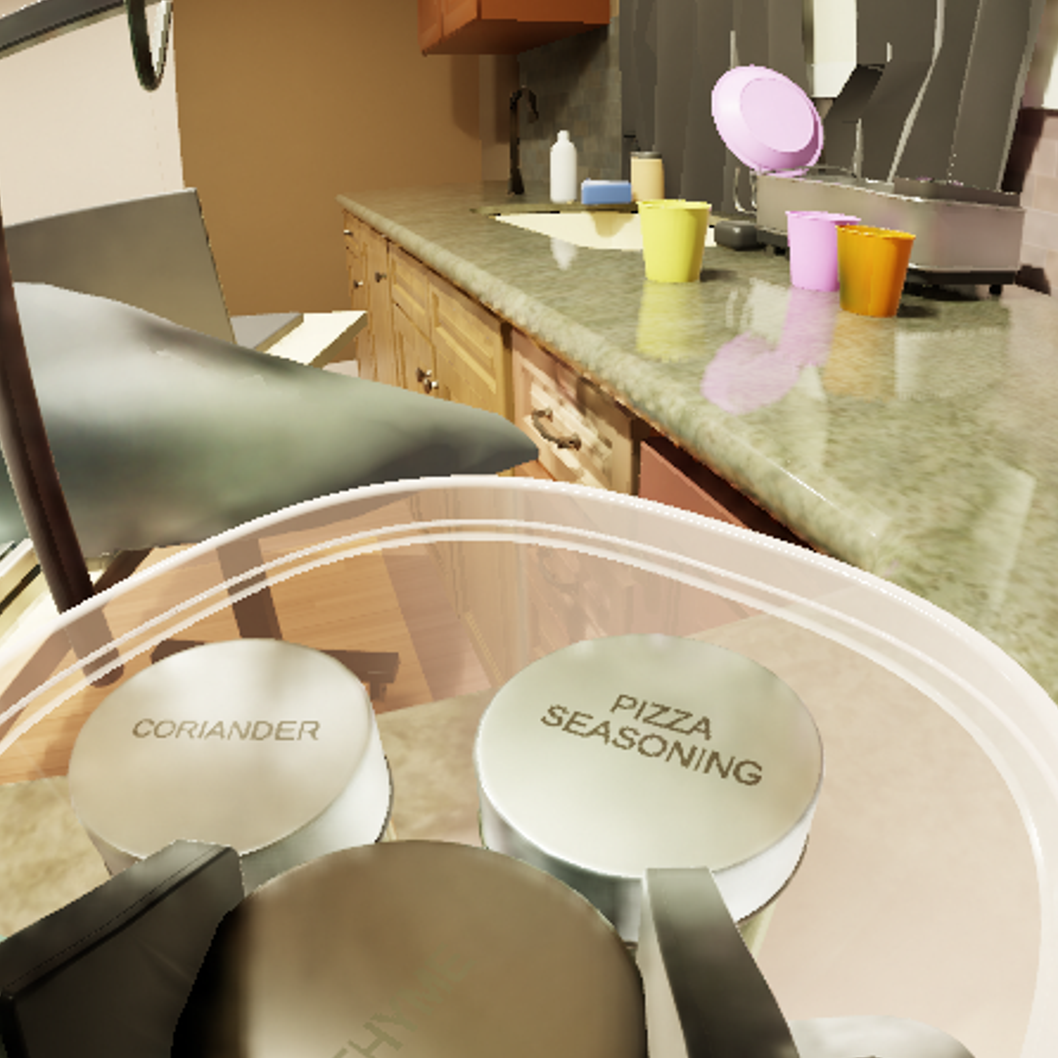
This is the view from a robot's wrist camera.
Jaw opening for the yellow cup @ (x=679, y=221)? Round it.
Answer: 7cm
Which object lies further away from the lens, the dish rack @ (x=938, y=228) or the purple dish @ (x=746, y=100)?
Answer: the purple dish
